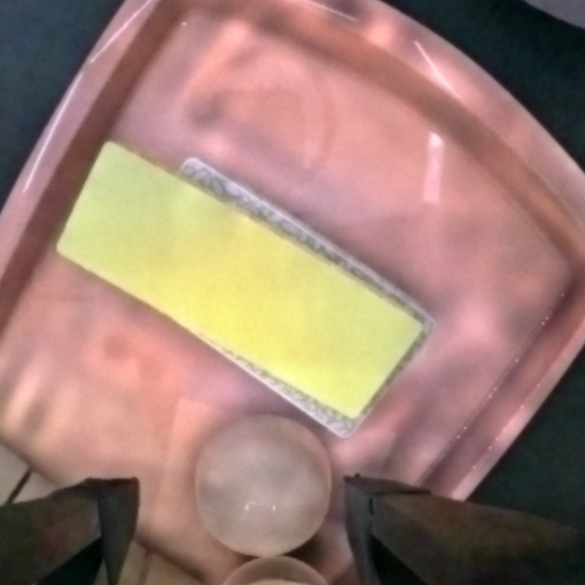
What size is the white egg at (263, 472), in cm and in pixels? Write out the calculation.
Physical span ≈ 3.8 cm
Endpoints: (263, 415), (263, 556)
Span in the image = 556 - 415 = 141 px
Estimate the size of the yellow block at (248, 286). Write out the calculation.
Physical span ≈ 7.4 cm
Endpoints: (81, 191), (393, 369)
Span in the image = sqrt((393 - 81)^2 + (369 - 191)^2) = 359 px
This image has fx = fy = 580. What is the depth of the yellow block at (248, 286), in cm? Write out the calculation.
Distance from the camera = focal length * physical span / span in the image = 580 * 7.4 / 359 = 12.0 cm
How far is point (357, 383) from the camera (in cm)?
12.0
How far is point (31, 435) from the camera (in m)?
0.164
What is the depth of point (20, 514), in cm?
9.3
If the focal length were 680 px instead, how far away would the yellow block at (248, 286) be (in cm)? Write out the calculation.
Distance from the camera = focal length * physical span / span in the image = 680 * 7.4 / 359 = 14.0 cm
